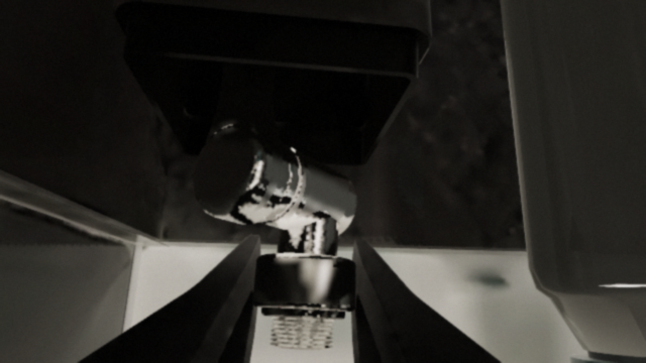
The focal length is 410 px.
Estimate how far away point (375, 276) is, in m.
0.085
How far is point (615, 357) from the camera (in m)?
0.111
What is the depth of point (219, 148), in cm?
9.1
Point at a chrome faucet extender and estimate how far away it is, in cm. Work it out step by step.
Location: (245, 128)
Endpoints: (221, 86), (339, 319)
Apparent span = sqrt((339 - 221)**2 + (319 - 86)**2) = 261 px
Actual span ~ 6.2 cm
Distance = focal length * actual span / apparent span = 410 * 6.2 / 261 = 9.7 cm
